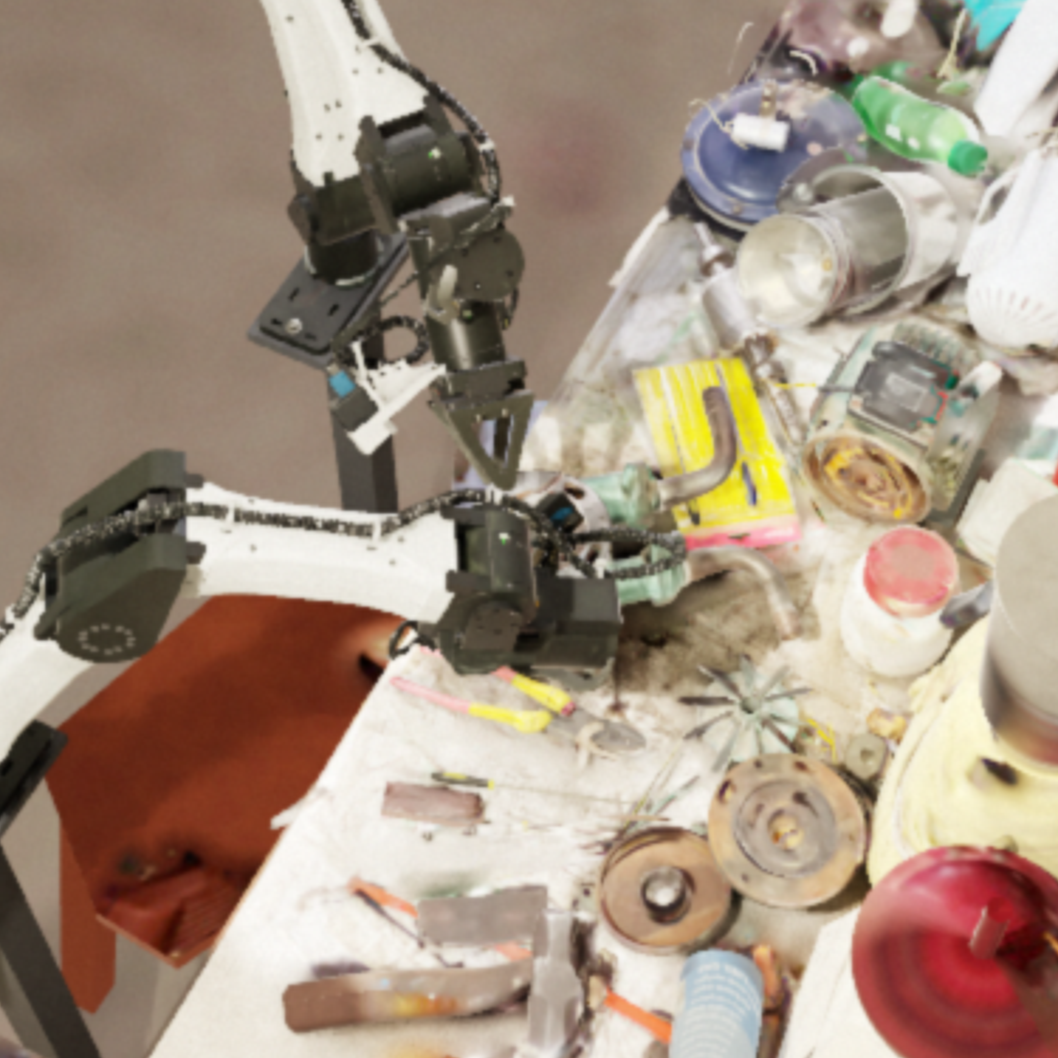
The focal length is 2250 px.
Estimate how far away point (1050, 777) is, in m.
1.56
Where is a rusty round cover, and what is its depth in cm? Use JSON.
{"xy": [624, 895], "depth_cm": 174.0}
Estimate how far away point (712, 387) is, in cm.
193.3
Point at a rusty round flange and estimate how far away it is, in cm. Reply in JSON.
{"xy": [754, 813], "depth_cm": 173.1}
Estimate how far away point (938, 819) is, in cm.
165.2
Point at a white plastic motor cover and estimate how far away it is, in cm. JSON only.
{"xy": [1050, 289], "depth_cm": 199.6}
